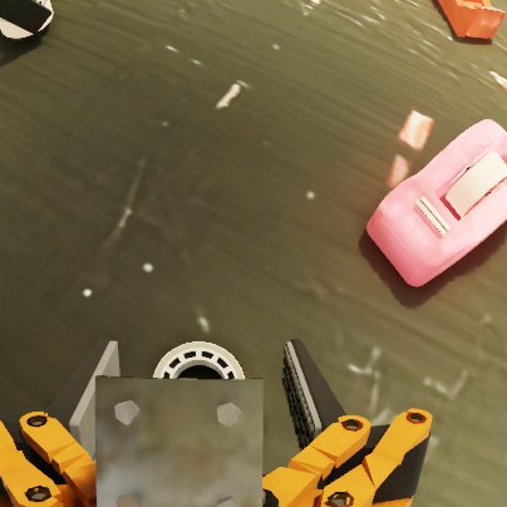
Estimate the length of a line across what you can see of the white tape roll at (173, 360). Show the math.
Physical size: about 3.5 cm
Opposite edges: (162, 359), (237, 360)
Apparent size = sqrt((237 - 162)^2 + (360 - 359)^2) = 75 px
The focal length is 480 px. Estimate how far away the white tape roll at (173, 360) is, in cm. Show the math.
Distance from the camera = focal length * physical size / apparent size = 480 * 3.5 / 75 = 22.4 cm
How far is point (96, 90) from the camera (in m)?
0.31
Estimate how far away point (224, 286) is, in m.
0.25
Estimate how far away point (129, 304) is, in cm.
24.2
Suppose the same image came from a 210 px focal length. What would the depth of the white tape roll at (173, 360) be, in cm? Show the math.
Distance from the camera = focal length * physical size / apparent size = 210 * 3.5 / 75 = 9.8 cm
